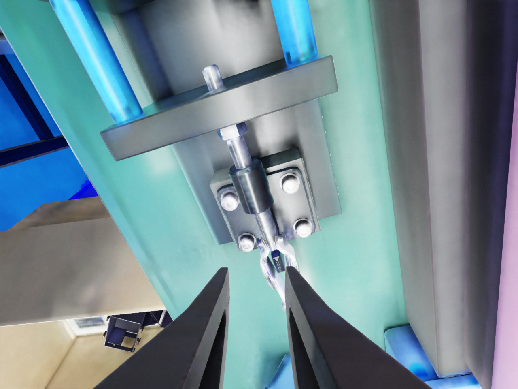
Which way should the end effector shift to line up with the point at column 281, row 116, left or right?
right
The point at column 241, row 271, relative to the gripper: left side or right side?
left
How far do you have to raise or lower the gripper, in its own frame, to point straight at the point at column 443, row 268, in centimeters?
5.0 down
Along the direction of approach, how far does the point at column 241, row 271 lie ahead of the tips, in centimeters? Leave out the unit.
12.6
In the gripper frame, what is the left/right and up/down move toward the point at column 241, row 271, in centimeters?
1.4 left, then 10.8 down
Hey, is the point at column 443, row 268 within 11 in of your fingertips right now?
Yep
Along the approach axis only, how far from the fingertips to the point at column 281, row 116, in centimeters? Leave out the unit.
10.9
